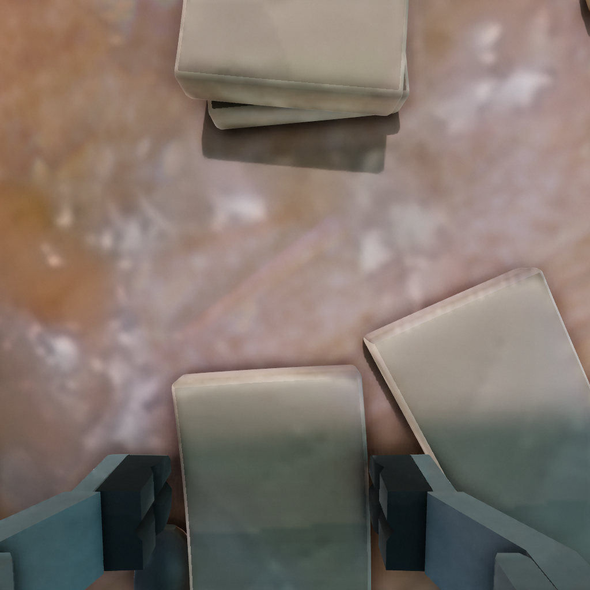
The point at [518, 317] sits 4 inches from the camera.
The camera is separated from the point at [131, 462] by 3 inches.
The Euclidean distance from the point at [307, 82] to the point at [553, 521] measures 5 inches.
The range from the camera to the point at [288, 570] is 4 inches.
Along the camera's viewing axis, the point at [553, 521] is 4 inches out.
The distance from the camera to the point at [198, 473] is 4 inches.
